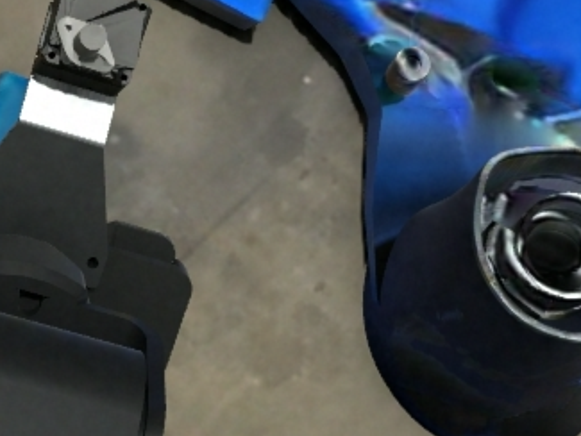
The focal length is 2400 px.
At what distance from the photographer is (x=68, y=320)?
64.8 centimetres

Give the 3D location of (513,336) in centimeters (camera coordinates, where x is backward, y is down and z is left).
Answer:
(-76.9, 3.8, -7.2)

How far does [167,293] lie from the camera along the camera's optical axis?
0.70 m

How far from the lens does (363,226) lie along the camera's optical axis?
0.88 m

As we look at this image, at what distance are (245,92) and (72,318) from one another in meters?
0.25

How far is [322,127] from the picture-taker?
2.902 feet

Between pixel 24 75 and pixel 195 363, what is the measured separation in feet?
0.40

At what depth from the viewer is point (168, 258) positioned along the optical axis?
72.9 cm

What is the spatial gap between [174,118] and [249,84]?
31mm

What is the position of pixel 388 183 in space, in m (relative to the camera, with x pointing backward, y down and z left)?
(-0.855, -0.012, -0.035)

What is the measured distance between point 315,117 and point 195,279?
0.253 ft

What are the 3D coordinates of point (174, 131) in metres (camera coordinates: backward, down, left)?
(-0.875, -0.031, 0.042)

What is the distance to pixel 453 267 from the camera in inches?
30.90

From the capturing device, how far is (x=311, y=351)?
86.1 centimetres

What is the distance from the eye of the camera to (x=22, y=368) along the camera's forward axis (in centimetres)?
59.9

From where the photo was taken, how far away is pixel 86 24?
653 millimetres
